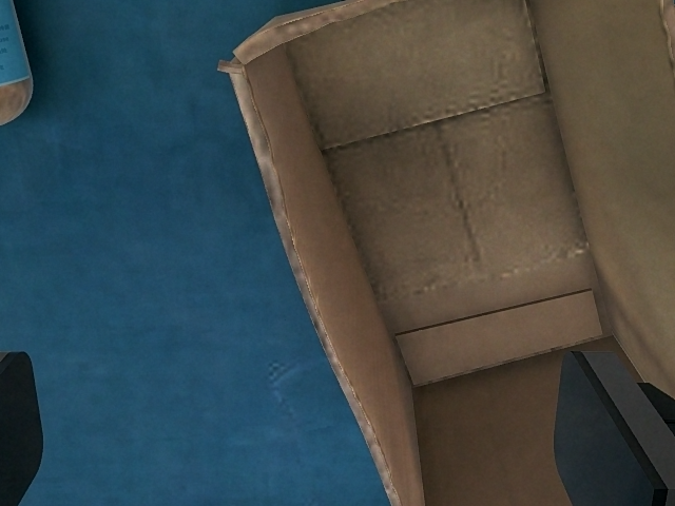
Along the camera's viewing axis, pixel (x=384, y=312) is 44.1 cm out.
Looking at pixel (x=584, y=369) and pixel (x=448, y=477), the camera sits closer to pixel (x=584, y=369).
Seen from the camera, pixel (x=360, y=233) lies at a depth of 42.4 cm.
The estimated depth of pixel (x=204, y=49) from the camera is 39.3 cm.
